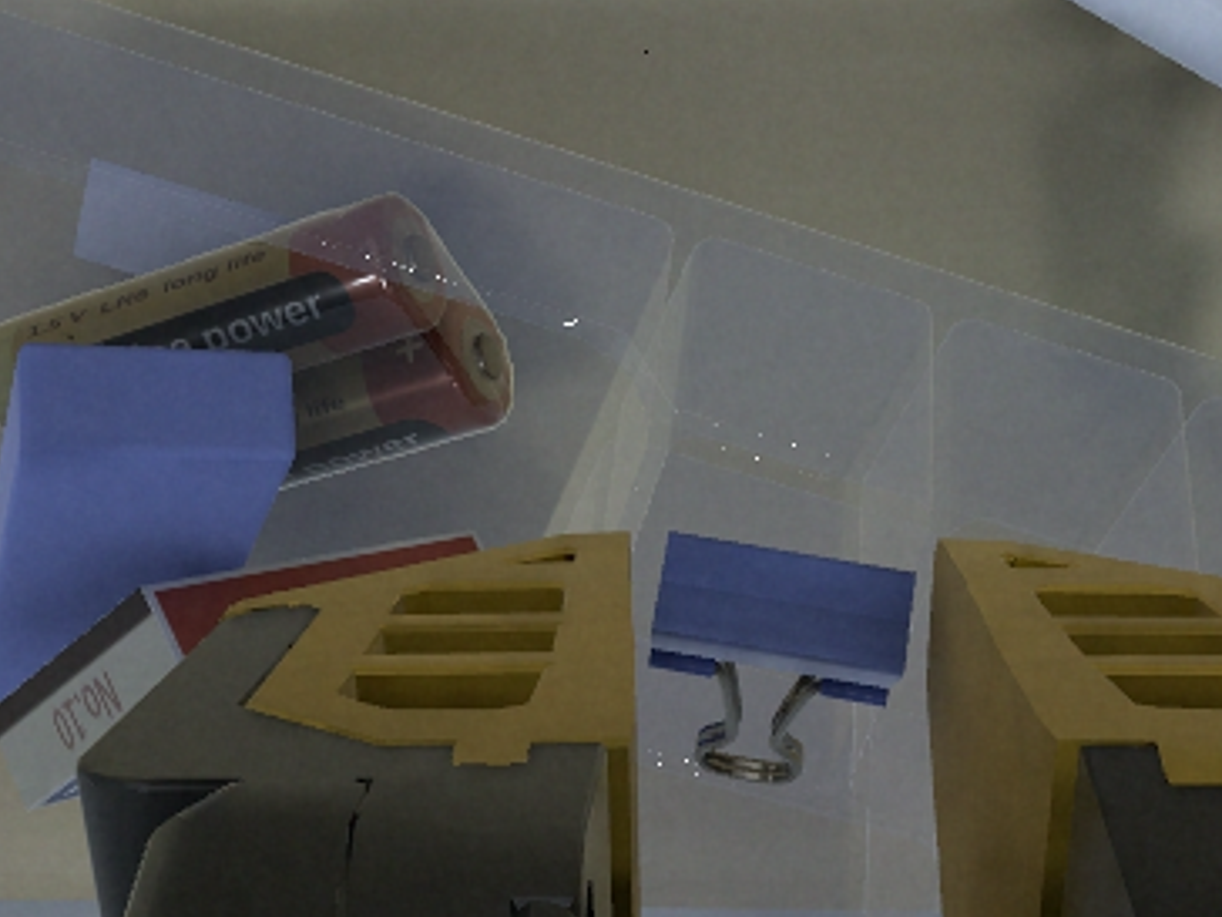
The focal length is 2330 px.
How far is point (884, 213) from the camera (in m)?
0.23
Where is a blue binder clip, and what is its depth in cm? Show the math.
Location: (696, 596)
Endpoints: (651, 646), (889, 686)
Size in the image = √((889 − 651)² + (686 − 646)²) = 241 px
True size ≈ 1.9 cm
Depth = focal length × true size ÷ size in the image = 2330 × 1.9 ÷ 241 = 18.4 cm
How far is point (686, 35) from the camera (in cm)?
22.1
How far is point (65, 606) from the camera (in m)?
0.24
